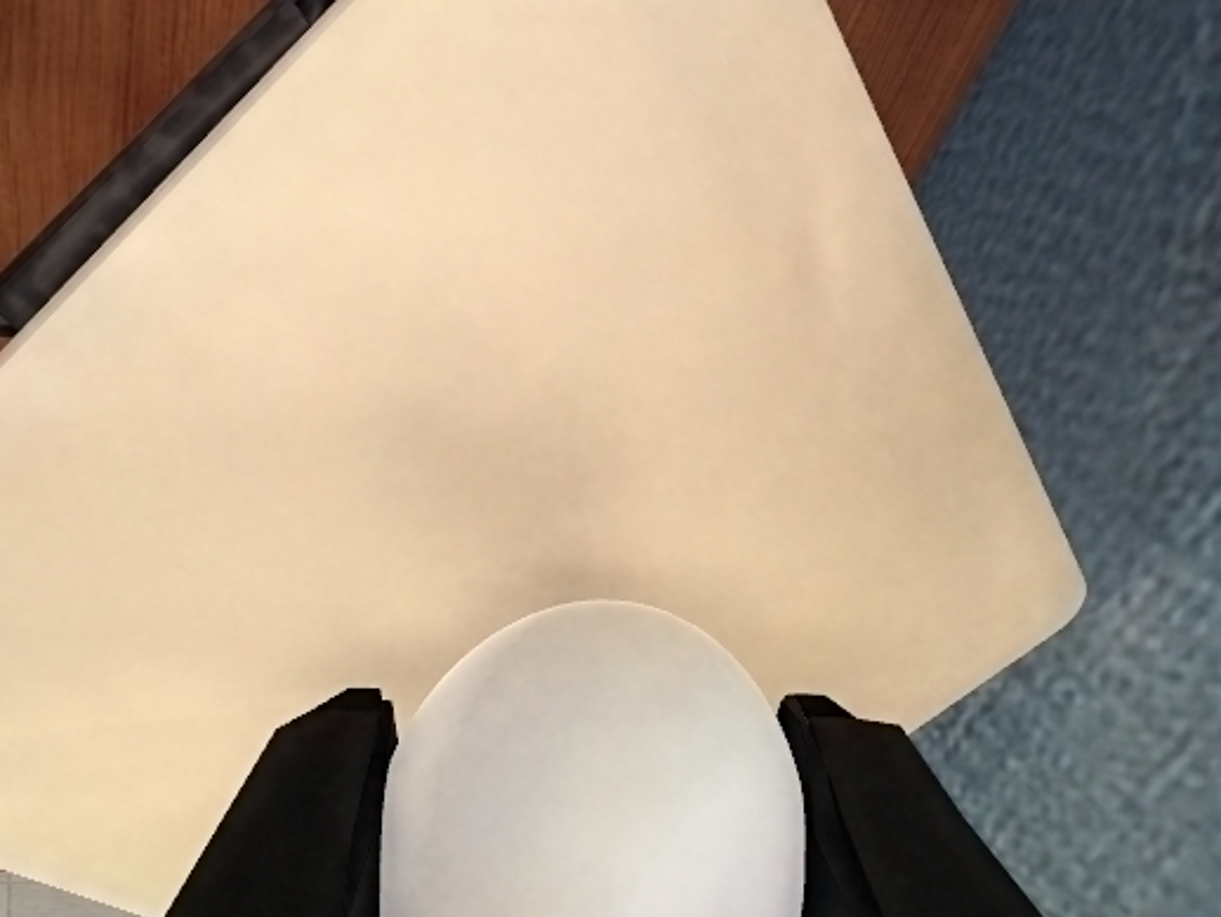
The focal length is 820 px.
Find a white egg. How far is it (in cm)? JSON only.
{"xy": [604, 842], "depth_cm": 6.3}
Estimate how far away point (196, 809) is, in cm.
11.9
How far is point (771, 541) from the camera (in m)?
0.119
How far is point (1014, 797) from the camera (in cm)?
17.4
